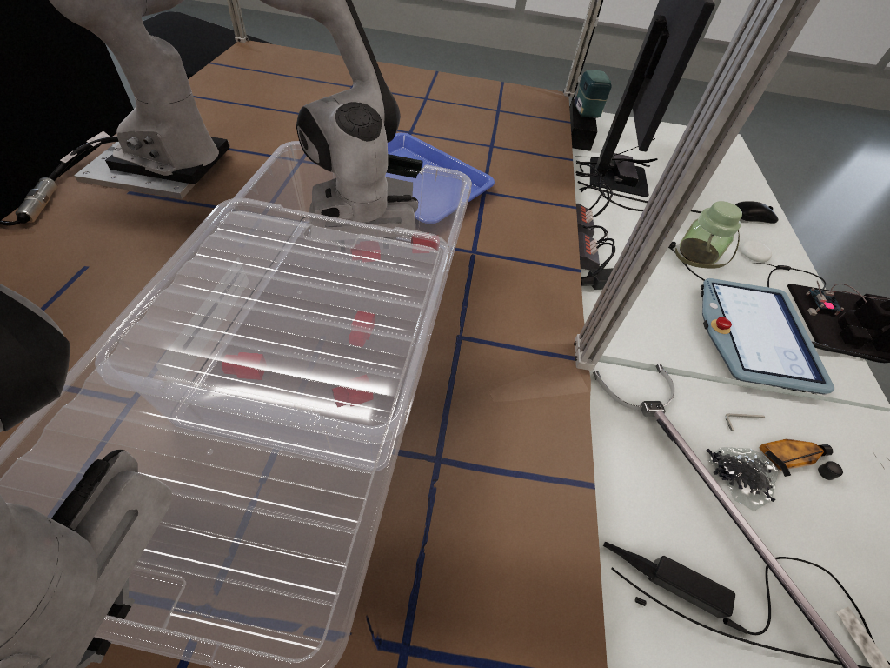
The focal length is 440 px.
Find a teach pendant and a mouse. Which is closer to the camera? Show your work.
Teach pendant: pixel (743, 338), depth: about 95.7 cm
Mouse: pixel (759, 212), depth: about 128.6 cm
Depths: 95.7 < 128.6
Closer to the camera: teach pendant
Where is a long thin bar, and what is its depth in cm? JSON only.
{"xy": [732, 511], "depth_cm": 71.2}
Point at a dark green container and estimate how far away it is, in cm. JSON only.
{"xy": [588, 87], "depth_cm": 142.4}
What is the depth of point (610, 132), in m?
1.296
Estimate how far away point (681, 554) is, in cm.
69.5
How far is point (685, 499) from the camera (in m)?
0.752
